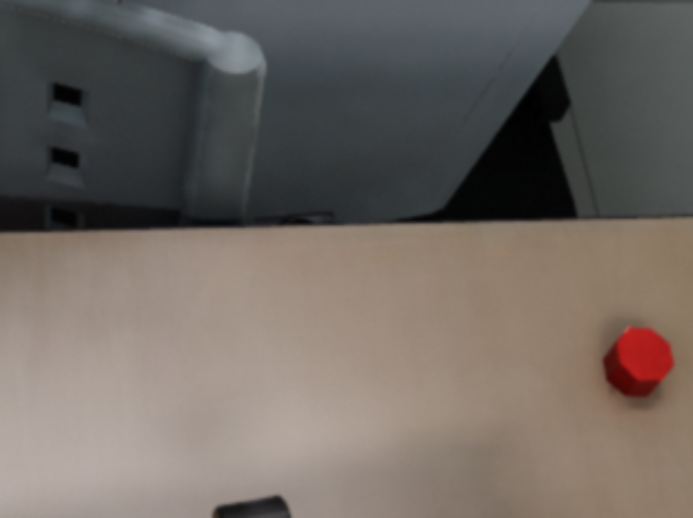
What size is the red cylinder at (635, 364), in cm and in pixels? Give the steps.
Real size ≈ 2.4 cm
Endpoints: (616, 388), (659, 336)
Size in pixels = √((659 - 616)² + (388 - 336)²) = 67 px
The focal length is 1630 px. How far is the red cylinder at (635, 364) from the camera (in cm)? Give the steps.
Depth = focal length × real size / size in pixels = 1630 × 2.4 / 67 = 58.4 cm
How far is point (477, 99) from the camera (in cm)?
118.3
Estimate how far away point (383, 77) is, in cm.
113.3
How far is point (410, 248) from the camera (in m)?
0.60
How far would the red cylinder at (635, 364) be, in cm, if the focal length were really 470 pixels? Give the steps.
Depth = focal length × real size / size in pixels = 470 × 2.4 / 67 = 16.8 cm
